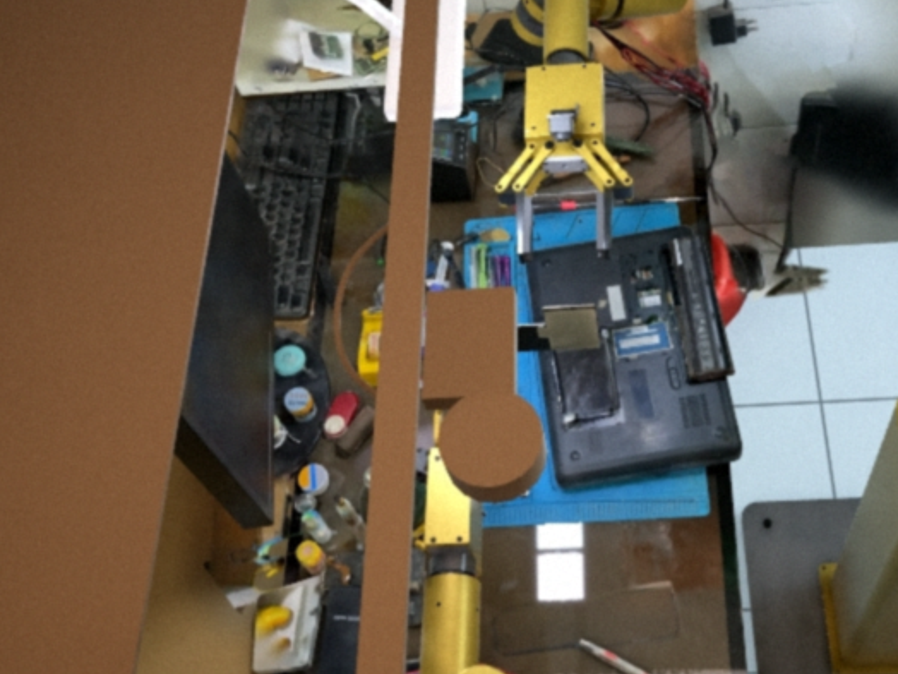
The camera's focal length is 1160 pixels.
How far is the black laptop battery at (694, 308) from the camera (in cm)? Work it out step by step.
Physical size ≈ 5.7 cm
Opposite edges: (675, 313), (719, 303)
Size in the image = √((719 − 675)² + (313 − 303)²) = 45 px
Distance = focal length × physical size / size in the image = 1160 × 5.7 / 45 = 146.9 cm
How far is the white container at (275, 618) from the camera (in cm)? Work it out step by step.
Physical size ≈ 10.0 cm
Opposite edges: (284, 671), (290, 585)
Size in the image = √((290 − 284)² + (671 − 585)²) = 86 px
Distance = focal length × physical size / size in the image = 1160 × 10.0 / 86 = 134.9 cm
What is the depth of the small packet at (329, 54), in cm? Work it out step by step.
Physical size ≈ 6.8 cm
Opposite edges: (301, 54), (351, 55)
Size in the image = √((351 − 301)² + (55 − 54)²) = 50 px
Distance = focal length × physical size / size in the image = 1160 × 6.8 / 50 = 157.8 cm
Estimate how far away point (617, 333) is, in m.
1.492
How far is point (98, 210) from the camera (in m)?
0.691
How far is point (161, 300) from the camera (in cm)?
65.1
